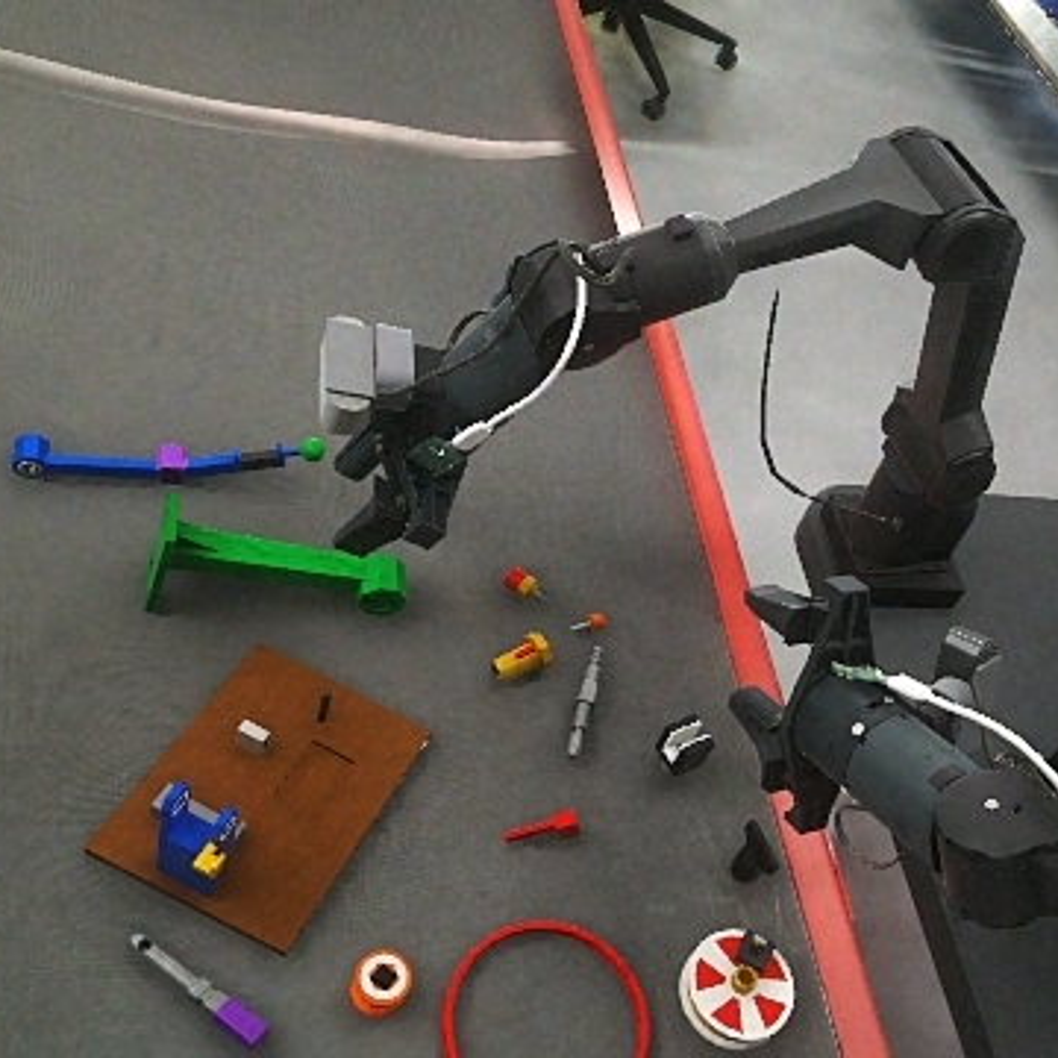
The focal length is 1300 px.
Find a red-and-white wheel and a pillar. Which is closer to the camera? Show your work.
Red-and-white wheel: pixel (747, 1009), depth ≈ 82.1 cm
Pillar: pixel (386, 574), depth ≈ 93.1 cm
Compare the depths: 82.1 < 93.1
Closer: red-and-white wheel
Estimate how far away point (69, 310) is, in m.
1.033
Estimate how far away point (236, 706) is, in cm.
85.3
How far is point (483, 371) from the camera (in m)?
0.795
